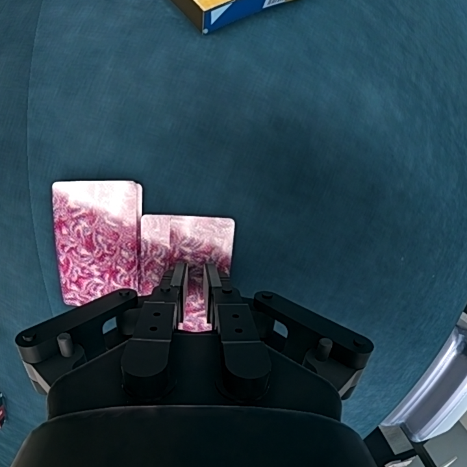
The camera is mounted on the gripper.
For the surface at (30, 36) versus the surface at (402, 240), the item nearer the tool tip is the surface at (402, 240).
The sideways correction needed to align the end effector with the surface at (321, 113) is 8 centimeters to the right.
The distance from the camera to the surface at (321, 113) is 13 centimeters.
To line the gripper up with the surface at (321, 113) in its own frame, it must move 11 centimeters up.
